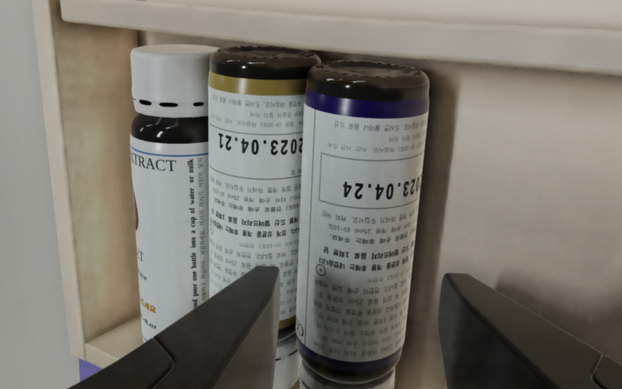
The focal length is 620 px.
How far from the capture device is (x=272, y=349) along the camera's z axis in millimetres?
96

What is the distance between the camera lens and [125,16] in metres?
0.127

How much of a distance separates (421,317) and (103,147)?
0.089 metres

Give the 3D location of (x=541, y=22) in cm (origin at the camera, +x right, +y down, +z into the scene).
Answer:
(4.1, -3.1, 11.0)

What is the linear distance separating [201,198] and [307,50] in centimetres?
4.0

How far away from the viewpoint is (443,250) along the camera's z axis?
5.19 inches

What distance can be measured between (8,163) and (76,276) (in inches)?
2.98

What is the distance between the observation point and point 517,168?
11.9cm

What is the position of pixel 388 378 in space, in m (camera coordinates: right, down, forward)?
(0.016, 0.039, 0.132)

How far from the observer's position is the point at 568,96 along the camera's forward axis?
111mm

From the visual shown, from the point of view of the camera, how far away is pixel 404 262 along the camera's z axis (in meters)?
0.121

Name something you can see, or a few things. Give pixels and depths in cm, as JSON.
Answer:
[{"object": "white bottle", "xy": [359, 303], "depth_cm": 12.0}]

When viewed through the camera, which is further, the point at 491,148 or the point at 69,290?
the point at 69,290

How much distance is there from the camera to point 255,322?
82mm

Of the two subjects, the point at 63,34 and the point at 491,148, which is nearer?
the point at 491,148

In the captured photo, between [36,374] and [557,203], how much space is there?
0.210m

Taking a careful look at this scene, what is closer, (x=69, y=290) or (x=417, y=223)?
(x=417, y=223)

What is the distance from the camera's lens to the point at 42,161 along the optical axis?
7.99 inches
